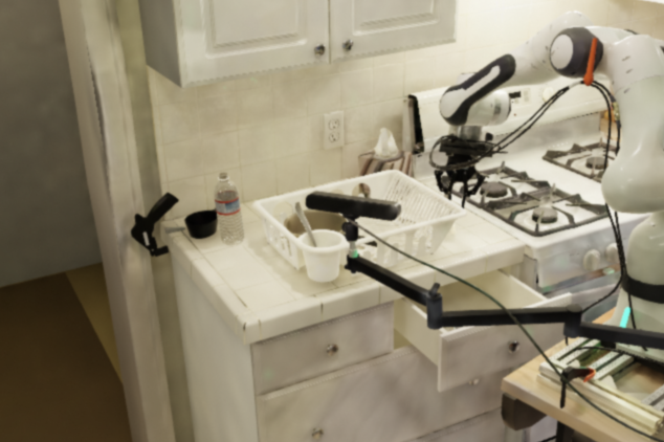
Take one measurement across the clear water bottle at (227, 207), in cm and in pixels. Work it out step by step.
Physical size ≈ 19.2 cm
Edge pixels: (223, 172), (233, 245)
Size in pixels = √((233 − 223)² + (245 − 172)²) = 74 px
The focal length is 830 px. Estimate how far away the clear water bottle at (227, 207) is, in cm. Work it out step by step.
Depth = focal length × physical size ÷ size in pixels = 830 × 19.2 ÷ 74 = 215.4 cm
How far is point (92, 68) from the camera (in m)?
2.094
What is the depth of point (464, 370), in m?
1.939
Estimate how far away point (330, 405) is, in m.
2.067
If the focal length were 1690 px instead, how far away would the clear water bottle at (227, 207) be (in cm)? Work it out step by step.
Depth = focal length × physical size ÷ size in pixels = 1690 × 19.2 ÷ 74 = 438.5 cm
